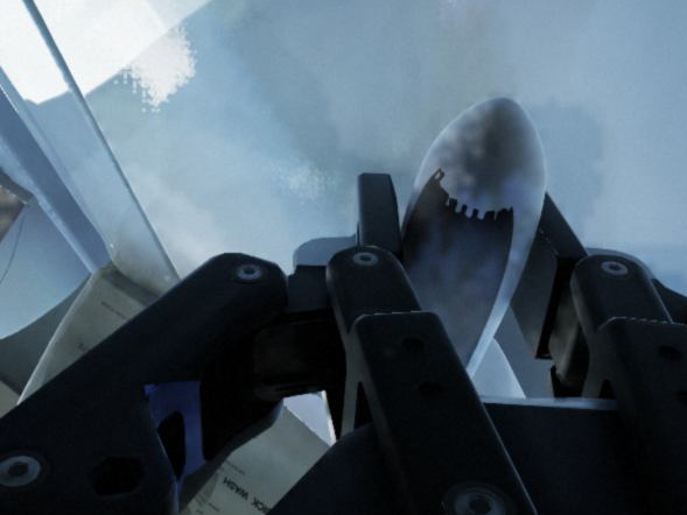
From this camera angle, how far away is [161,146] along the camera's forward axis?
1.206ft

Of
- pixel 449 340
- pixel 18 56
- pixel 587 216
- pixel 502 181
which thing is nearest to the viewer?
pixel 449 340

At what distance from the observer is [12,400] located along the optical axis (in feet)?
2.896

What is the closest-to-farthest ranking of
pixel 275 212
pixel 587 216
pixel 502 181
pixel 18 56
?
pixel 502 181 < pixel 587 216 < pixel 275 212 < pixel 18 56

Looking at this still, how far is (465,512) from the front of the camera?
0.073 meters

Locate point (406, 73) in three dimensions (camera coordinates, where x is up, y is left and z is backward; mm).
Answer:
(50, -17, -212)

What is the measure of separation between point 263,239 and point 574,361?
25.5 cm

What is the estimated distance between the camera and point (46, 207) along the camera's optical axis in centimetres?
65.1

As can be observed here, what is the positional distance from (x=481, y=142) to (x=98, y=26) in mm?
231

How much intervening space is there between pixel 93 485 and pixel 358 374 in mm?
35

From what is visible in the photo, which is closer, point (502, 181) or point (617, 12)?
point (502, 181)

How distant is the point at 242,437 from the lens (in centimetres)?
12.1

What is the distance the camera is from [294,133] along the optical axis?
27.3 cm

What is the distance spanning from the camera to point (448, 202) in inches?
5.27

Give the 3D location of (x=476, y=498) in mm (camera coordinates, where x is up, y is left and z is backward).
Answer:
(-23, -13, -75)

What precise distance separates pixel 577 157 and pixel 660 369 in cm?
11.1

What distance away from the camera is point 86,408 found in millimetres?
89

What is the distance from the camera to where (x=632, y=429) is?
0.300 feet

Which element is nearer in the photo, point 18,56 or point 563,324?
point 563,324

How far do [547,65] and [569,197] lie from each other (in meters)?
0.043

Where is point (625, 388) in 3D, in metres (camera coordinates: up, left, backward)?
(-0.016, -0.034, -0.096)

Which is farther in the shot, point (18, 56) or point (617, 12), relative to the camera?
point (18, 56)

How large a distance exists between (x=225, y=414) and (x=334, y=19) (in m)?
0.129
